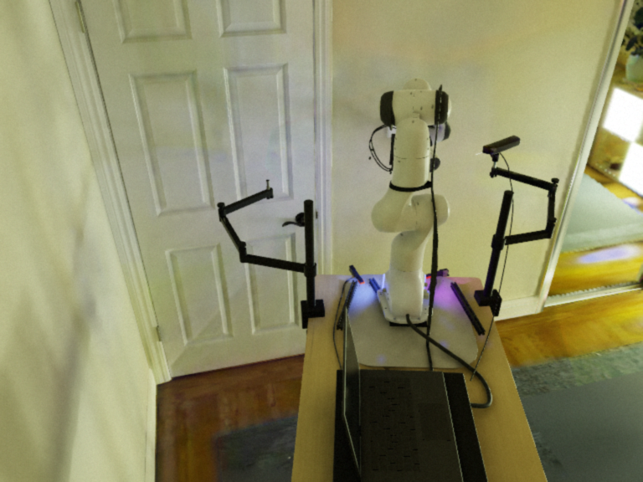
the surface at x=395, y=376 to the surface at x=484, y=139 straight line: 4.7 feet.
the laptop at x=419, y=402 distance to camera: 4.5 feet.
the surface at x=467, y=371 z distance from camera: 5.2 feet.
